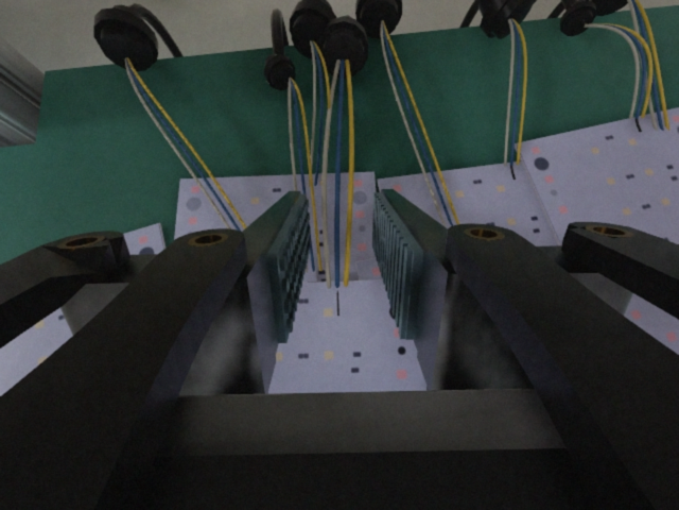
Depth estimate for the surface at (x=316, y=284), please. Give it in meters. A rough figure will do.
about 0.12 m

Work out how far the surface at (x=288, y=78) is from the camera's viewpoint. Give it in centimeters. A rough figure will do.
about 14 cm

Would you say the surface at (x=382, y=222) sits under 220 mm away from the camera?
yes

